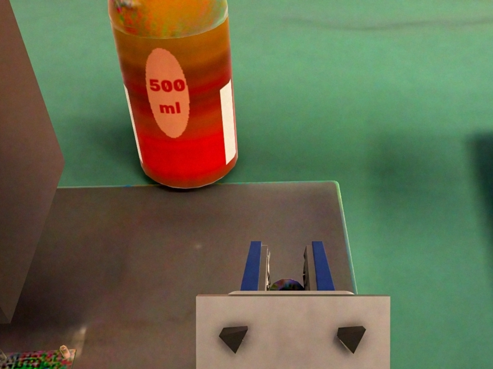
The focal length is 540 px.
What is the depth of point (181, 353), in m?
0.298
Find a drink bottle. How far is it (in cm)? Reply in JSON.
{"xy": [181, 117], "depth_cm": 34.5}
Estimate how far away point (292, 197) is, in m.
0.386
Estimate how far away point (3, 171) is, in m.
0.170
